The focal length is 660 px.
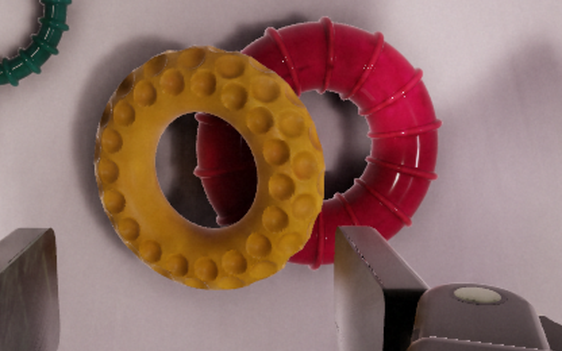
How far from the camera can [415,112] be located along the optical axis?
0.249 meters

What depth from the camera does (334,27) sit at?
244mm

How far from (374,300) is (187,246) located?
0.159m

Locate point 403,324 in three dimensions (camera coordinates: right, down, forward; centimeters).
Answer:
(1.4, 1.7, 7.7)

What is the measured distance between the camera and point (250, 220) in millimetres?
225

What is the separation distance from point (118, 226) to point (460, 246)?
0.474ft

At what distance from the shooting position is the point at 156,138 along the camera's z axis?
9.40 inches

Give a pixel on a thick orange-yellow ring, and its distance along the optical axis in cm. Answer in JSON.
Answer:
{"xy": [206, 251], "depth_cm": 23.1}

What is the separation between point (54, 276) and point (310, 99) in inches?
6.78

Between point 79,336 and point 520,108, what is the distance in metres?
0.206

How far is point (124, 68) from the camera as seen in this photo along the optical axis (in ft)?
0.831

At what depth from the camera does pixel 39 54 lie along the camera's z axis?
9.32 inches

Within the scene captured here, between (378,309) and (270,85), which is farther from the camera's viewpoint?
(270,85)

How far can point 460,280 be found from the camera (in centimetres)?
29.0

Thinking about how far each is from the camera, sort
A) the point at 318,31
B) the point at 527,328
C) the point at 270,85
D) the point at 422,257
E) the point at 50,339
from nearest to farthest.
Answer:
the point at 527,328 → the point at 50,339 → the point at 270,85 → the point at 318,31 → the point at 422,257

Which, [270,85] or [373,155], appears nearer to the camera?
[270,85]

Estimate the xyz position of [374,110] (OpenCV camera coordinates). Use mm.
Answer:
(35, -24, 250)

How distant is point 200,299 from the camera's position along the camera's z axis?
271 millimetres
